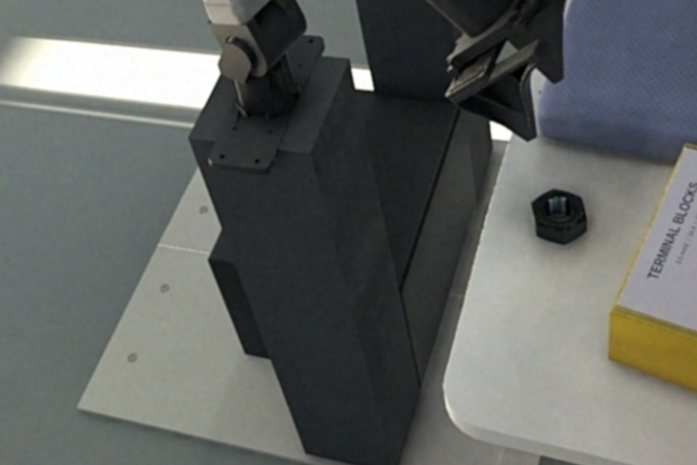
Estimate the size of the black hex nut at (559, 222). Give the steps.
Physical span ≈ 5.5 cm
Opposite edges: (553, 188), (564, 245)
Apparent span = sqrt((564 - 553)^2 + (245 - 188)^2) = 58 px
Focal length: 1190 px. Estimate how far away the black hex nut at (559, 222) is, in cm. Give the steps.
Depth = focal length * physical span / apparent span = 1190 * 5.5 / 58 = 112.8 cm
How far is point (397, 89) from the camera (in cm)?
185.7
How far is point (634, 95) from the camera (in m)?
1.12
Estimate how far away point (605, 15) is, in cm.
119.6
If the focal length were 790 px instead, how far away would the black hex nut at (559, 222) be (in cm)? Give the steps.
Depth = focal length * physical span / apparent span = 790 * 5.5 / 58 = 74.9 cm
